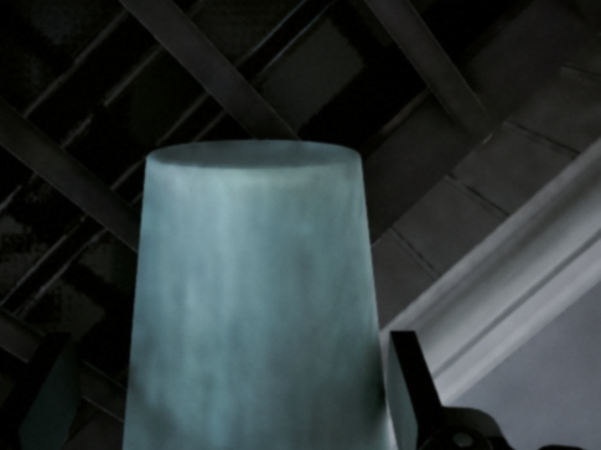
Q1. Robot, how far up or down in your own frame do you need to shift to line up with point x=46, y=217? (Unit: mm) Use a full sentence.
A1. In the tool frame, the up-or-down offset from the tool line to point x=46, y=217 is 17 mm up.

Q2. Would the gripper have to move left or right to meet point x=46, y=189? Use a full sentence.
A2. To grasp point x=46, y=189, the jaws have to slide left.

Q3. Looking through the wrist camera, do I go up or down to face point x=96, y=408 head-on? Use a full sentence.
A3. For pointing at point x=96, y=408, the required shift in the wrist image is down.

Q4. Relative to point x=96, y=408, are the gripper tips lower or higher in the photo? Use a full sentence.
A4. The gripper tips are higher in the photo.

